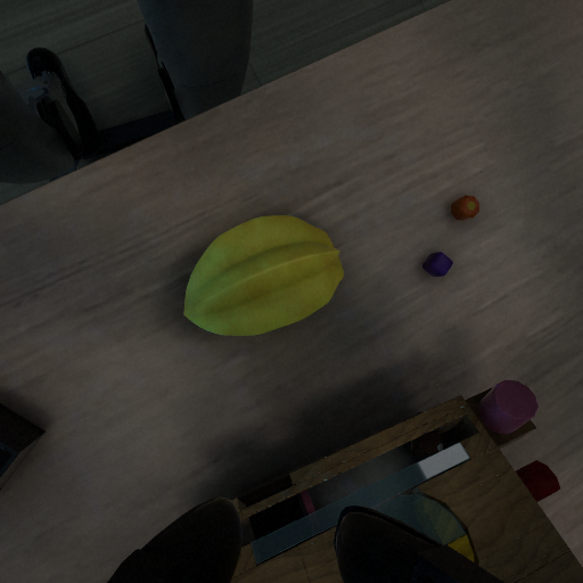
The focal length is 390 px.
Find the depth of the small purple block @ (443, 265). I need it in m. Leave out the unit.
0.269

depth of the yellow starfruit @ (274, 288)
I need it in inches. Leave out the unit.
8.4

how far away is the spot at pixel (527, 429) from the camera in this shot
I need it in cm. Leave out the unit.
21.0

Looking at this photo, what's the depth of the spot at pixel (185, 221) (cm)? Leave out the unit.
25.1

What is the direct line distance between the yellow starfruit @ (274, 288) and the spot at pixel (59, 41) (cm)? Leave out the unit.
98.8

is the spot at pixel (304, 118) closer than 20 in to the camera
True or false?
true

